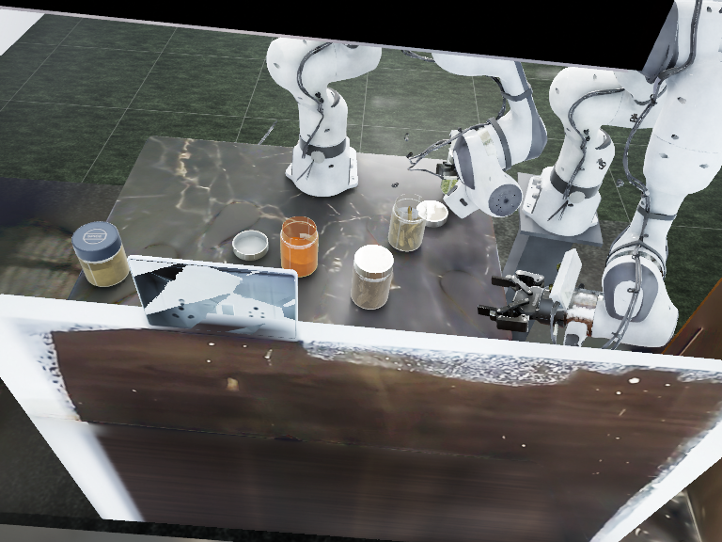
distance from camera to point x=265, y=106?
A. 298 cm B. 1035 cm C. 1928 cm D. 555 cm
=> A
Let me know how far beyond point x=200, y=153 point x=9, y=282 sits along the viewing direction.
A. 32 cm B. 111 cm C. 60 cm
=> C
Distance of point x=460, y=331 from the lens?
A. 27 cm B. 246 cm C. 56 cm D. 118 cm
=> D
Which lies at a shorter distance from the camera: point x=622, y=175 or point x=518, y=327?
A. point x=622, y=175 B. point x=518, y=327
=> B
At what distance from the camera does point x=637, y=214 appear?
A. 544 cm B. 313 cm C. 104 cm D. 180 cm
=> C
What's the as-the-crow-flies distance from point x=637, y=214 to point x=200, y=153?
A. 50 cm B. 224 cm C. 106 cm
=> C
In the actual world, point x=9, y=282 is how far from point x=460, y=331?
A. 114 cm B. 274 cm C. 177 cm D. 426 cm
=> C
If I drew a straight line from point x=265, y=106 to point x=622, y=175, how long would it be?
A. 65 cm B. 108 cm C. 301 cm D. 180 cm
=> D
